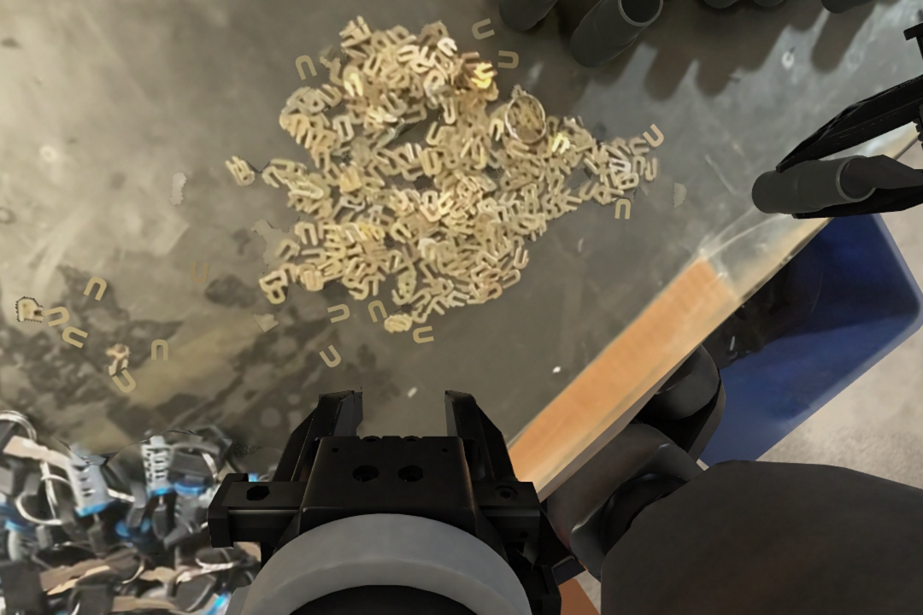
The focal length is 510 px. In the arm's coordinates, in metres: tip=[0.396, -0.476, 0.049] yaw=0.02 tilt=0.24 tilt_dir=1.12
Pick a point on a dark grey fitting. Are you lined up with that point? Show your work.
Dark grey fitting: at (821, 178)
Going straight down, the gripper lands at: (388, 359)
Gap right in the image ≈ 0.199 m
Gap up in the image ≈ 0.092 m
Image right, in the arm's axes = (cos(yaw), sin(yaw)) = (cos(0.02), sin(0.02)) = (1.000, 0.020)
Image up, in the arm's axes = (-sin(yaw), cos(yaw)) = (-0.020, 1.000)
Move = gap right × image right + gap up × image up = 0.199 × (1.000, 0.020) + 0.092 × (-0.020, 1.000) = (0.197, 0.096) m
New position = tip + move = (0.396, -0.476) + (0.197, 0.096) = (0.593, -0.380) m
Distance to move = √(0.197² + 0.096²) = 0.219 m
Lined up (within 0.02 m)? 0.219 ≥ 0.02, so no
